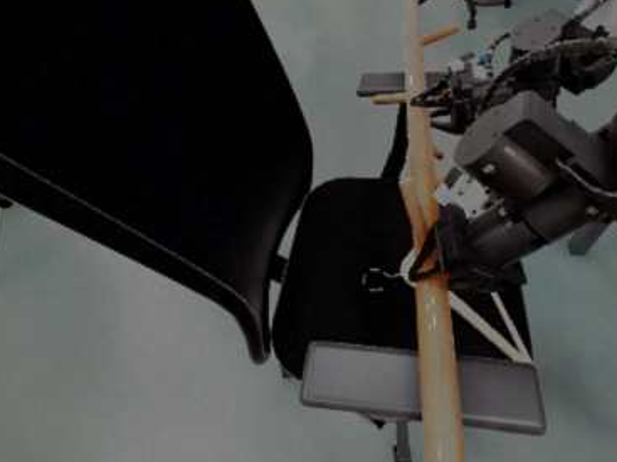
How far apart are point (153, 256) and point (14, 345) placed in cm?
128.8

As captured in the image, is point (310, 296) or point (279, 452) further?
point (279, 452)

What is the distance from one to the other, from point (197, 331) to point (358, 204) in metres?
0.727

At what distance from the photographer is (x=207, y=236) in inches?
20.06

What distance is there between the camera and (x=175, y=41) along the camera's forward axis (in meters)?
0.519

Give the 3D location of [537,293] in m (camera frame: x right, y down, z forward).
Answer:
(0.737, 0.199, 1.088)

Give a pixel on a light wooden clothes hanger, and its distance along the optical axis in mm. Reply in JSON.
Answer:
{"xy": [471, 315], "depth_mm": 633}

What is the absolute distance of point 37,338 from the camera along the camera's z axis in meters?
1.318

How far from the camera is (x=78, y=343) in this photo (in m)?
1.279

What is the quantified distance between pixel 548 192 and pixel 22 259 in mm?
1836

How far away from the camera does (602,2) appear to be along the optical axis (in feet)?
1.336

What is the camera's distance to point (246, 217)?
2.057 ft

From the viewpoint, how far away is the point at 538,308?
106.0 centimetres

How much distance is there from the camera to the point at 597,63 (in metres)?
0.440

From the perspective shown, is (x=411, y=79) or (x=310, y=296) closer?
(x=411, y=79)

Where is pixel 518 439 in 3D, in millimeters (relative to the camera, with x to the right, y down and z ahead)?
(542, 533, 882)

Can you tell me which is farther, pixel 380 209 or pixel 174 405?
pixel 174 405

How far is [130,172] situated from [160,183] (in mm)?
41
